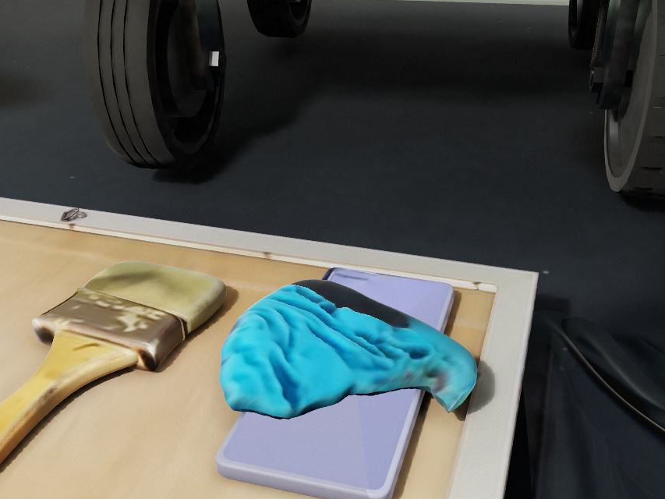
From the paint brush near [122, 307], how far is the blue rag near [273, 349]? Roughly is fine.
4 inches
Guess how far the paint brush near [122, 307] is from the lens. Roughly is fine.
15 inches
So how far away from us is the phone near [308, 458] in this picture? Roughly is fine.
12 inches
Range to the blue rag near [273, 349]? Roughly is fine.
13 inches
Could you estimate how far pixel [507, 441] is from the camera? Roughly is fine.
12 inches
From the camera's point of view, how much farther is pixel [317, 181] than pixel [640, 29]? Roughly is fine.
4 inches
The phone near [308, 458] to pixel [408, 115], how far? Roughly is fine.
19 inches
